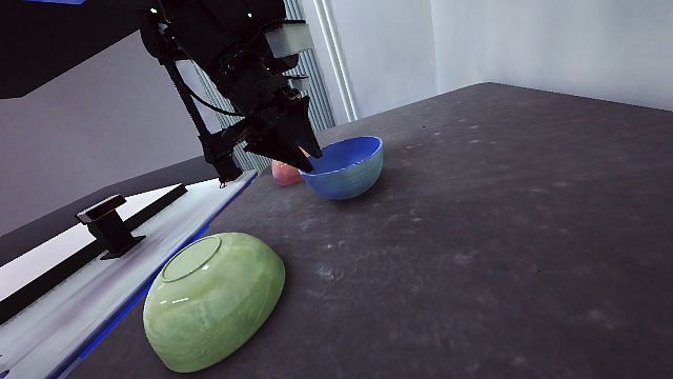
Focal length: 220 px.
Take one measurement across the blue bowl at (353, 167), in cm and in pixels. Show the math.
True size ≈ 12.3 cm
Edge pixels: (307, 182), (382, 157)
Size in pixels = √((382 - 307)² + (182 - 157)²) = 79 px
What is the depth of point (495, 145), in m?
0.37
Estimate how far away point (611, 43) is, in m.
0.36
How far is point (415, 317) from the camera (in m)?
0.18
